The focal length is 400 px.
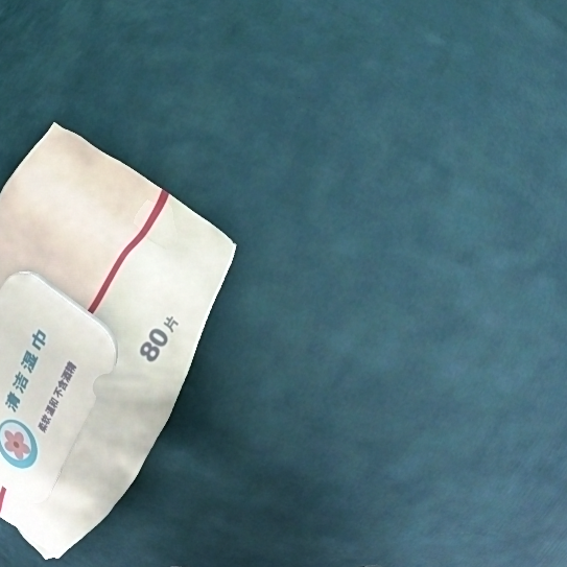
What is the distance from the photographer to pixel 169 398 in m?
0.125

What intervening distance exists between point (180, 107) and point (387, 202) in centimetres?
8.7

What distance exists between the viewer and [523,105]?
144mm

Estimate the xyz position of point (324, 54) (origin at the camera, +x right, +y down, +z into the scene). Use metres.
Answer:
(0.017, -0.090, 0.140)

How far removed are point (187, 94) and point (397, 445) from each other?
165 mm

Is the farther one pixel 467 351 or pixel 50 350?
pixel 467 351

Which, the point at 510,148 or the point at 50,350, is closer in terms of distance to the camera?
the point at 50,350

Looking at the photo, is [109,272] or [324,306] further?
[324,306]

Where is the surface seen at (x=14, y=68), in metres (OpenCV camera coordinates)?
(-0.119, -0.101, 0.134)

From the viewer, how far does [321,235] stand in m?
0.146

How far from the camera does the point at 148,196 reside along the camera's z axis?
12.8 cm

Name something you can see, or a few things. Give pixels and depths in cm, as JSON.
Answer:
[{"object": "white wet wipe packet", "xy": [68, 337], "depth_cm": 11.9}]

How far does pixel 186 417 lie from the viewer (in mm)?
150

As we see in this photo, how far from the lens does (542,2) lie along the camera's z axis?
0.455 ft

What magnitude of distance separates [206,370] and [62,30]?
16.2 cm

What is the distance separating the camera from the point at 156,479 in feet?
0.501

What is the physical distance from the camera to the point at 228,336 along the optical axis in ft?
0.486

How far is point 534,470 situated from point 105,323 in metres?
0.208
